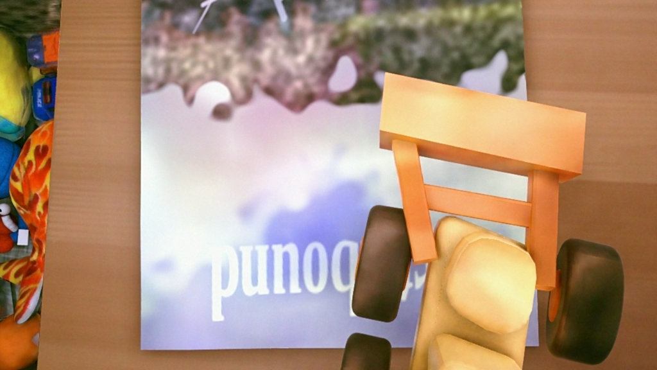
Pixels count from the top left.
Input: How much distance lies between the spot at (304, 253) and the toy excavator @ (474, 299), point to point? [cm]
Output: 15.3
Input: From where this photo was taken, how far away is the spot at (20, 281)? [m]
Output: 0.767
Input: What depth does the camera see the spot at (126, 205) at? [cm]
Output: 31.1
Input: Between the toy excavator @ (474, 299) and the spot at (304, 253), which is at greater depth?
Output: spot at (304, 253)
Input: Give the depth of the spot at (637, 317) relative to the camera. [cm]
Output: 28.0
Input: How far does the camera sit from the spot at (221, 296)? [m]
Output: 0.298
